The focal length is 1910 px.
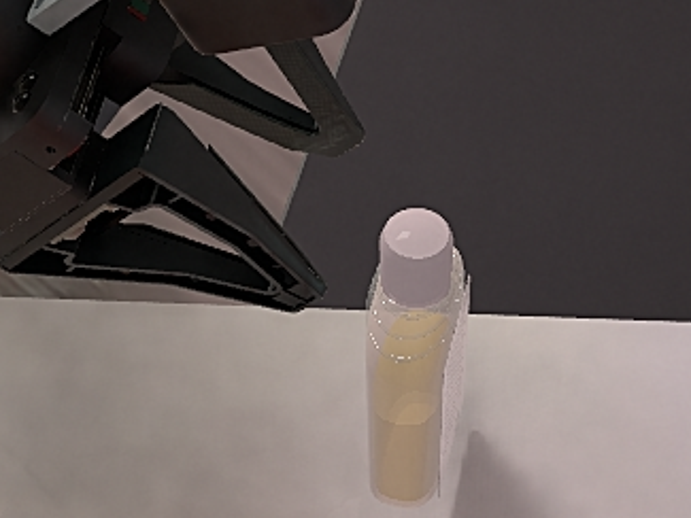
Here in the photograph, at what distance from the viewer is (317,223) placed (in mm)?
1092

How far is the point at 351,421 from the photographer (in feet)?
2.157

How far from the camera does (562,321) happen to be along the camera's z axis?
683mm

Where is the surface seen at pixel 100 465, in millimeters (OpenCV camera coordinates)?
(-83, 70, 647)

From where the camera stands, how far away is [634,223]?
3.573 feet

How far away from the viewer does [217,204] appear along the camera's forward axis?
465 mm

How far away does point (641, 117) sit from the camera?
114.1 cm

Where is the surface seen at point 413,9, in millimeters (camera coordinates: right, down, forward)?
(43, -157, 1203)

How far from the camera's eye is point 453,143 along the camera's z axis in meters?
1.130

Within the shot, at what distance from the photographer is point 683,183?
1.108 meters

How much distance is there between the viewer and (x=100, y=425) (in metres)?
0.657
